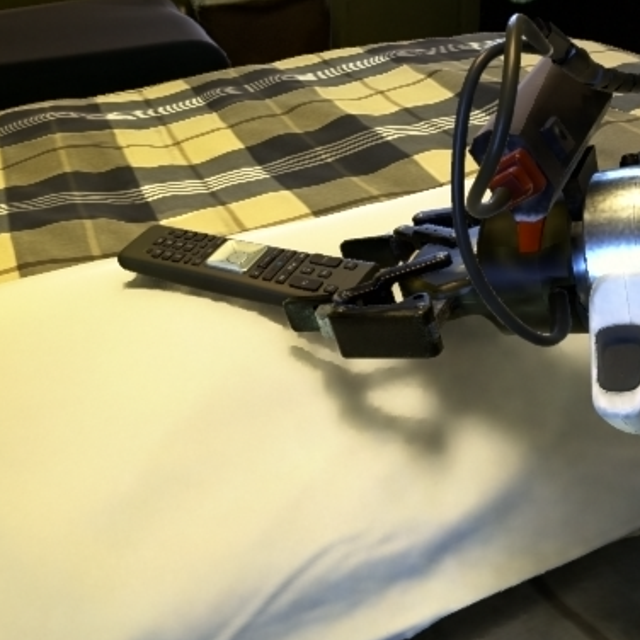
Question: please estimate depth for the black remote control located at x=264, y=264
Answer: ~50.7 centimeters

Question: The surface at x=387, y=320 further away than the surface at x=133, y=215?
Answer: no

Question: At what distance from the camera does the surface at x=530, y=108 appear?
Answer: ~34.4 centimeters

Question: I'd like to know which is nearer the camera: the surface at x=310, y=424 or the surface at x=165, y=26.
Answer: the surface at x=310, y=424

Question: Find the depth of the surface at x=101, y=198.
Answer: ~90.3 centimeters

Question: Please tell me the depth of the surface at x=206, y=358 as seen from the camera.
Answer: ~47.8 centimeters

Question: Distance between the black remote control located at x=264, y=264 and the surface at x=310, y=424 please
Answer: ~11.6 centimeters

